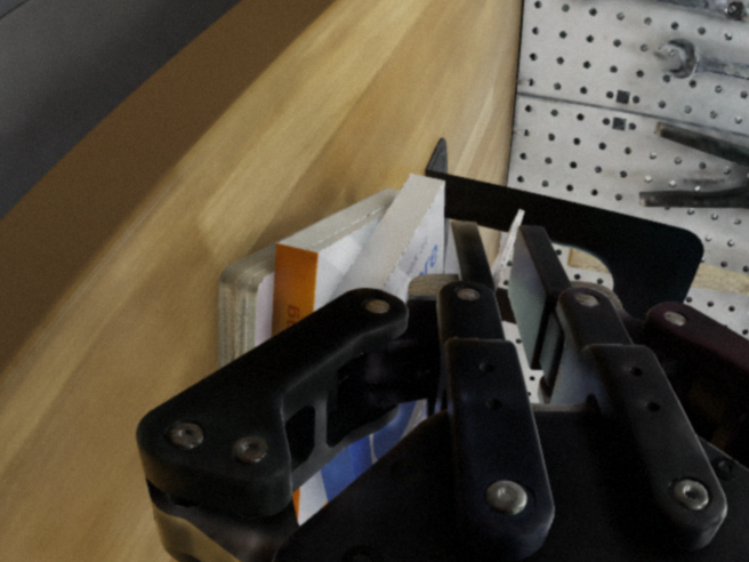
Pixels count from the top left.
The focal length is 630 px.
The left/right gap between the gripper fingers and the large wrench seen at (687, 55) measures 8.8 inches to the right.
Looking through the camera, the large wrench seen at (687, 55) is about 18.6 inches away.
According to the wrist camera, the large wrench seen at (687, 55) sits relative to the claw's center line at 0.5 inches up.
